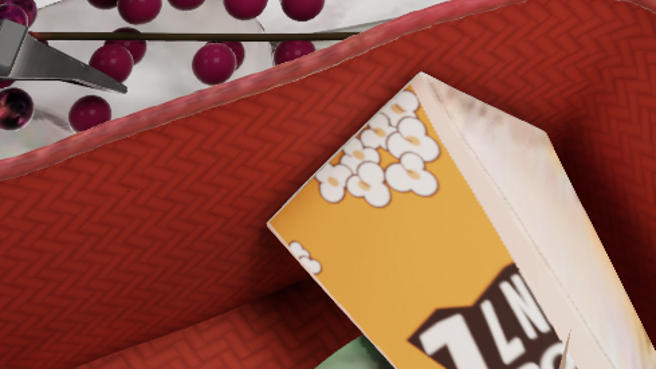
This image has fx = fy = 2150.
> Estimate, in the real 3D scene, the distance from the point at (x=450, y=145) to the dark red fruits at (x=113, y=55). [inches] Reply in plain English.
My estimate is 6.0 inches.
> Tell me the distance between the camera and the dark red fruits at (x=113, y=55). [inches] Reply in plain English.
Roughly 35.5 inches from the viewpoint.
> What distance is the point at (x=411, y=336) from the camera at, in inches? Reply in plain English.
33.0 inches.
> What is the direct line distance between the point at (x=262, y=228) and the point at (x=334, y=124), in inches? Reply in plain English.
Roughly 2.5 inches.
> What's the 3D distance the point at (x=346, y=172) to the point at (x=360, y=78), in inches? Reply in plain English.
Approximately 1.7 inches.
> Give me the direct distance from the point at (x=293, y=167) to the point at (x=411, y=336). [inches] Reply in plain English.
roughly 3.5 inches
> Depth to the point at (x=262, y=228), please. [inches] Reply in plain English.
It's about 35.4 inches away.
